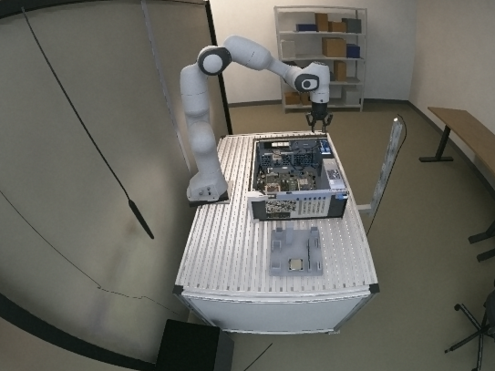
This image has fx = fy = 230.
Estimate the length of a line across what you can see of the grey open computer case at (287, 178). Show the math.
True span ≈ 41.8 cm
Endpoints: (248, 180), (342, 176)
Apparent span = √((342 − 248)² + (180 − 176)²) = 94 px
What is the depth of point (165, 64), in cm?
122.5
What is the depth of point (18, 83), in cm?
36.2
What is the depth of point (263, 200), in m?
0.930
